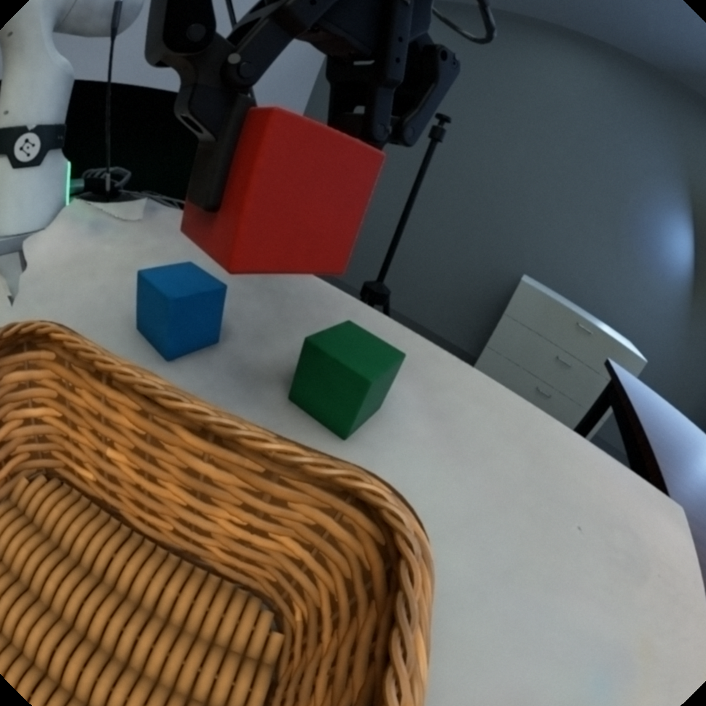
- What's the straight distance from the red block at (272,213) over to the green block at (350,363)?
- around 0.109 metres
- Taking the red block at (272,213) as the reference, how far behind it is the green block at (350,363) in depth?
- around 0.097 metres
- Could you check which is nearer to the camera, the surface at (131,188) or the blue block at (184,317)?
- the blue block at (184,317)
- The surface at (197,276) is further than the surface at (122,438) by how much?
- around 0.110 metres
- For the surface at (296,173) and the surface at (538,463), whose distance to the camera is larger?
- the surface at (538,463)
